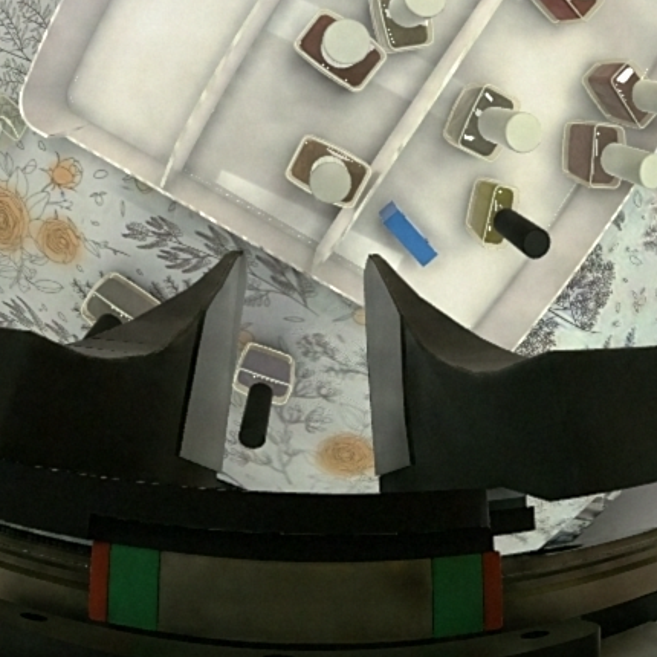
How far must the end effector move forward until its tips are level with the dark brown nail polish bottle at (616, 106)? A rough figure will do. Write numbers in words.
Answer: eight centimetres
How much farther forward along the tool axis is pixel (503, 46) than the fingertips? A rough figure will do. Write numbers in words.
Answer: eleven centimetres
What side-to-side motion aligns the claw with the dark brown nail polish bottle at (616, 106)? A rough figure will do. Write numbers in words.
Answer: right fifteen centimetres
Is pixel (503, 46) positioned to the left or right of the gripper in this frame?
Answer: right
